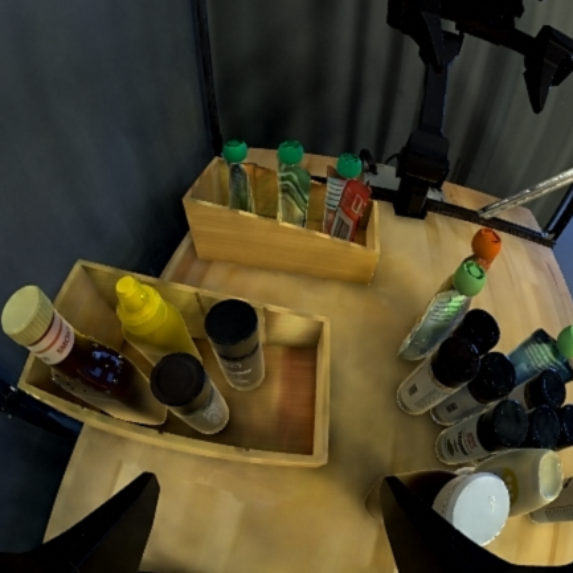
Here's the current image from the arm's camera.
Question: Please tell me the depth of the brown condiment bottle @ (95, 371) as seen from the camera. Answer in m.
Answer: 0.177

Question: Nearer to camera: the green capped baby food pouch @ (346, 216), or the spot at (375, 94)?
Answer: green capped baby food pouch @ (346, 216)

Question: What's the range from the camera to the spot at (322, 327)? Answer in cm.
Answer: 30.4

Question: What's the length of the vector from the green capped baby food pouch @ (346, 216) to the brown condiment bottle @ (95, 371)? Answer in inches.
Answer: 13.0

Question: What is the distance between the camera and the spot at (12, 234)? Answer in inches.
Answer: 11.9

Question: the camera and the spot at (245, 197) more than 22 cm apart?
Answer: Yep.

